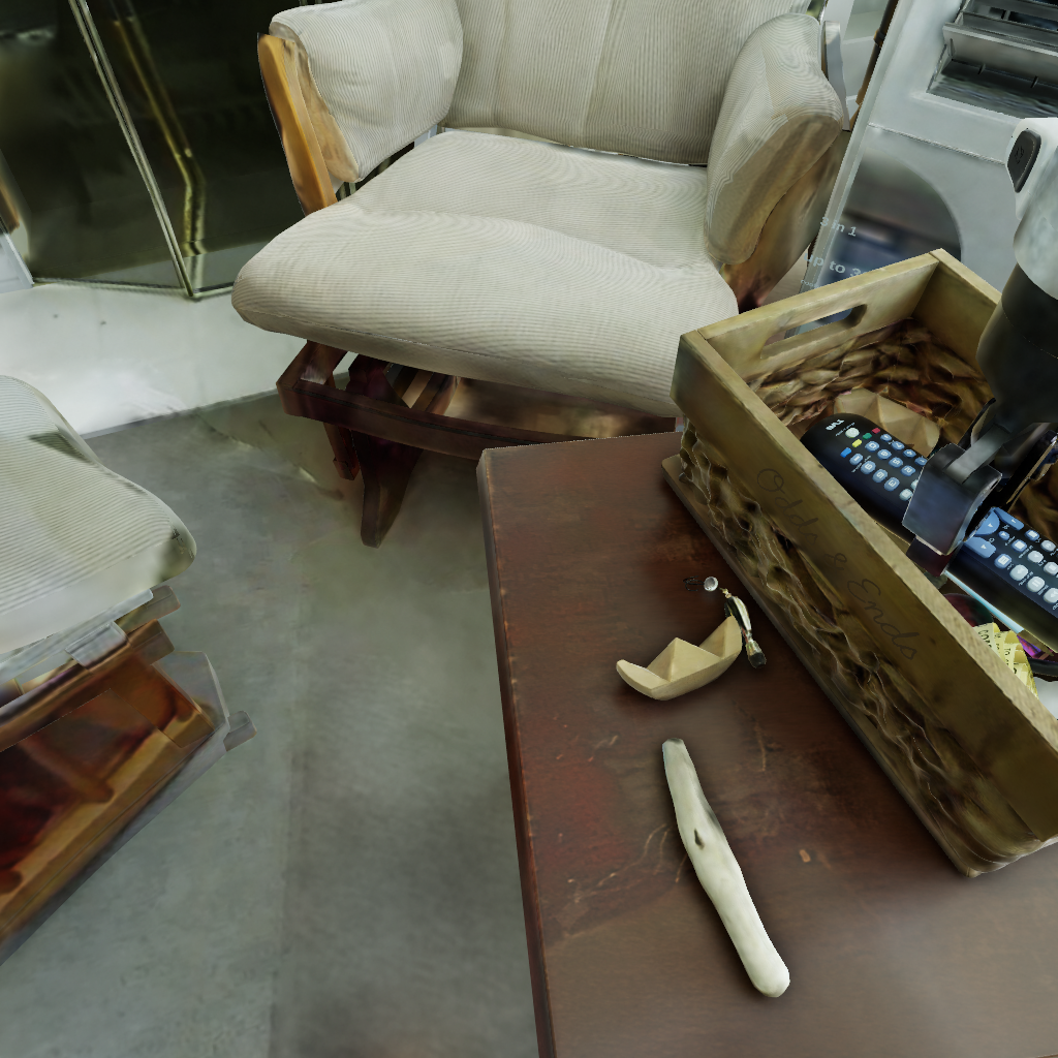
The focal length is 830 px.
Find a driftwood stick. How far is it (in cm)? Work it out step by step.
Location: (738, 915)
Opposite edges: (698, 879), (737, 861)
Apparent size = sqrt((737 - 698)^2 + (879 - 861)^2) = 43 px
Real size: about 2.0 cm
Distance = focal length * real size / apparent size = 830 * 2.0 / 43 = 38.6 cm
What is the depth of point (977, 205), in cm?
71.6
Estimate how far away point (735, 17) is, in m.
1.012
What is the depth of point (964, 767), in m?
0.375
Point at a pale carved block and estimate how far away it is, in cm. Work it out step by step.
Location: (673, 678)
Opposite edges: (630, 686), (741, 641)
Apparent size = sqrt((741 - 630)^2 + (686 - 641)^2) = 120 px
Real size: about 6.8 cm
Distance = focal length * real size / apparent size = 830 * 6.8 / 120 = 47.0 cm
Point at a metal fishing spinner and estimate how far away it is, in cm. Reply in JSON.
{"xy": [711, 583], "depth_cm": 50.2}
